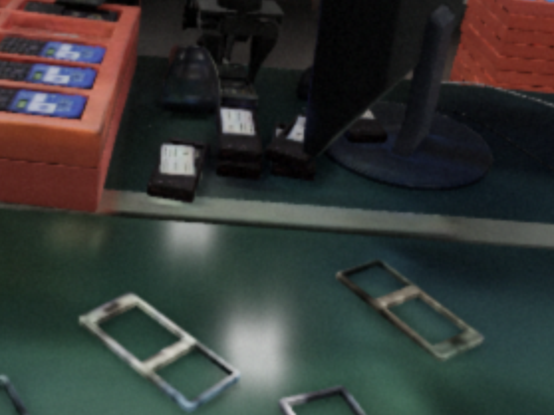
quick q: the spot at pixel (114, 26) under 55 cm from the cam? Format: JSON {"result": false}
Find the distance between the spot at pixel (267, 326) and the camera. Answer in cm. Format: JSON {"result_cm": 67.2}
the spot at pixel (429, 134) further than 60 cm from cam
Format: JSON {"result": true}
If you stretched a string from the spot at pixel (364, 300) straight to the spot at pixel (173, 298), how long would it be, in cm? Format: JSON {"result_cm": 16.1}
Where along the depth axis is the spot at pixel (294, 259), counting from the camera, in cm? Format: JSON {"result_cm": 76.0}
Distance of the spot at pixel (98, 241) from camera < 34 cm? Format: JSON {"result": false}
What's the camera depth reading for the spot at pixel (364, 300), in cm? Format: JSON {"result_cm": 71.9}
